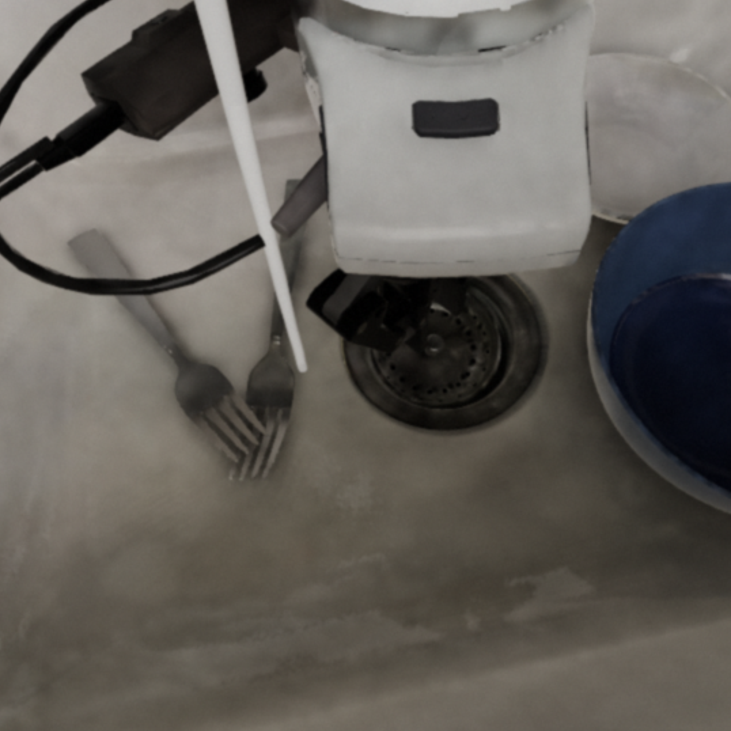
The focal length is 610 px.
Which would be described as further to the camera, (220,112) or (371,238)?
(220,112)

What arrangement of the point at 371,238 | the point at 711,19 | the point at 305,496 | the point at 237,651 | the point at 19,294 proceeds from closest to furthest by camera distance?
the point at 371,238, the point at 237,651, the point at 305,496, the point at 19,294, the point at 711,19

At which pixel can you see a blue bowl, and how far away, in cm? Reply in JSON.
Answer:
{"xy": [714, 326], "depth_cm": 32.8}

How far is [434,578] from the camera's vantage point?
0.294m

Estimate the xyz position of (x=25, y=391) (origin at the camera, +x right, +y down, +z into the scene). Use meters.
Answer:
(-0.182, 0.013, 0.333)

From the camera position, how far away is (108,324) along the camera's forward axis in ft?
1.177

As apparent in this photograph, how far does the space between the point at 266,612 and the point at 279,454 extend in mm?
74

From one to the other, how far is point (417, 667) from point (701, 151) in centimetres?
34.2

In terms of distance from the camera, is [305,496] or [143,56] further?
[305,496]

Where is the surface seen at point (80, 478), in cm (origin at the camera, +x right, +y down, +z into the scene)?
(-14.6, 5.7, 32.4)

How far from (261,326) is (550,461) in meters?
0.176

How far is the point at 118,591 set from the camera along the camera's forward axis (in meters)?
0.302

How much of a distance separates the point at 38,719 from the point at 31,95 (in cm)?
32.7

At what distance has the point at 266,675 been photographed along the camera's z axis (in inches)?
10.54

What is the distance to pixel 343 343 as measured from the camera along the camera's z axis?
0.350m

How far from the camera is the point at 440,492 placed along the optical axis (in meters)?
0.313

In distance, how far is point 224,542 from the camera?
0.309 metres

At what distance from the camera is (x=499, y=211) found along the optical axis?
0.449ft

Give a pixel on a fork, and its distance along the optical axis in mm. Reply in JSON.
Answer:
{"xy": [190, 394], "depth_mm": 334}
